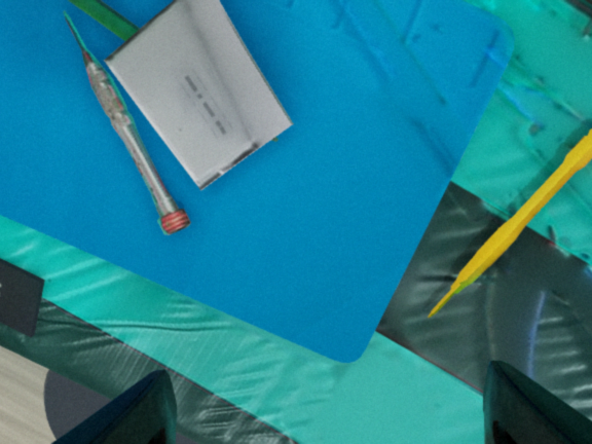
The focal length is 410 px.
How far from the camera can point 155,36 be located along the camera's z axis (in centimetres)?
19.3

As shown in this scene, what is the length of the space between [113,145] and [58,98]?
0.119ft

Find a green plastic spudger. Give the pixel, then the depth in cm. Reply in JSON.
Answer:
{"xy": [117, 25], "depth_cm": 19.8}

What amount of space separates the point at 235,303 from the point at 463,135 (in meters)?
0.15

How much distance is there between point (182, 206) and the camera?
0.23 meters

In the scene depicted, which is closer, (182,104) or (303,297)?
(182,104)

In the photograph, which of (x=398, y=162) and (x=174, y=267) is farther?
(x=174, y=267)

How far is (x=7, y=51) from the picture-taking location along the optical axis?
22.3 centimetres

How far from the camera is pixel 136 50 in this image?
19.7cm

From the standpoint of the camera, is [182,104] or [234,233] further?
[234,233]

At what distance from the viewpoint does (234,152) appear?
0.20 m

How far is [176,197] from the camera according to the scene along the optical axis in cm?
22.7

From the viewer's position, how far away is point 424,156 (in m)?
0.19

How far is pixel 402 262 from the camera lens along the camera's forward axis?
211 mm

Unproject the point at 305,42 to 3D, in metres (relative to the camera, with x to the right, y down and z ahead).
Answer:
(0.005, -0.083, 0.191)

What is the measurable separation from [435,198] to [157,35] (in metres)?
0.15

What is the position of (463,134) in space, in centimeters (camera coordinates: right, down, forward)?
(7.8, -4.1, 18.8)

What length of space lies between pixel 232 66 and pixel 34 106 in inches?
4.52

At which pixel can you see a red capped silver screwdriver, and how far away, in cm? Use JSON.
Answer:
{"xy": [123, 127], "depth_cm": 21.4}

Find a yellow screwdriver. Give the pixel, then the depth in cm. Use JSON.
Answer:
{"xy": [552, 183], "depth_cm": 18.1}

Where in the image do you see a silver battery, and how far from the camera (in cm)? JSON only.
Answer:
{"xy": [212, 75], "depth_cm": 19.4}
